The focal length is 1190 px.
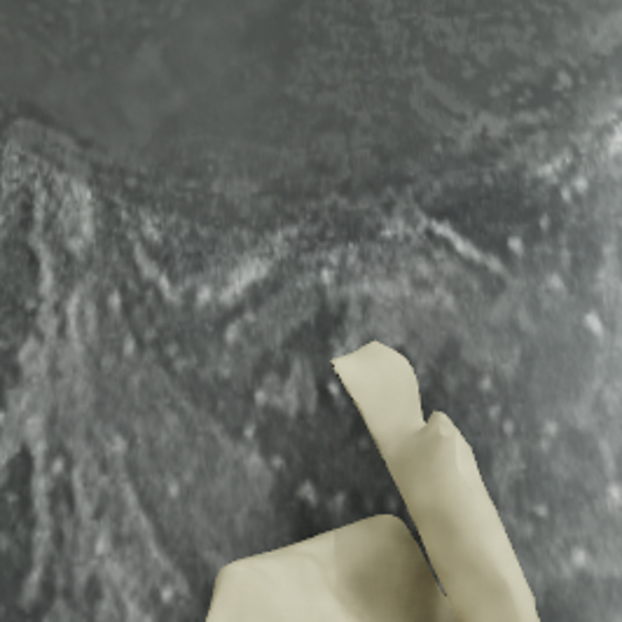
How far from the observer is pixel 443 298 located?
0.638 feet

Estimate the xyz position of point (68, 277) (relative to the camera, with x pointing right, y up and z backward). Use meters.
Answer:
(-0.040, 0.006, -0.198)

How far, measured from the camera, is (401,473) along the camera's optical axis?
14.8cm

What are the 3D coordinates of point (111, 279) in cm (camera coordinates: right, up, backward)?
(-3.3, 0.5, -19.8)

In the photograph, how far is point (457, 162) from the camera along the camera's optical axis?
203 millimetres

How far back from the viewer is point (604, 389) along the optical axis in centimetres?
18.8

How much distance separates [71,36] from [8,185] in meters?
0.031

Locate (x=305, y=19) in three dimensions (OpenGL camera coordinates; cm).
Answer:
(-0.1, 5.2, -21.5)

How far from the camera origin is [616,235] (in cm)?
19.7

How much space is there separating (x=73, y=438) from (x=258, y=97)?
0.067m

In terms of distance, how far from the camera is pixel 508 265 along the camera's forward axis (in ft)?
0.643

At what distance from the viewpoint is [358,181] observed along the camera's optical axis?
20.3 cm

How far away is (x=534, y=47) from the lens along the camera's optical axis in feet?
0.693

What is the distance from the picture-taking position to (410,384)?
0.160 metres
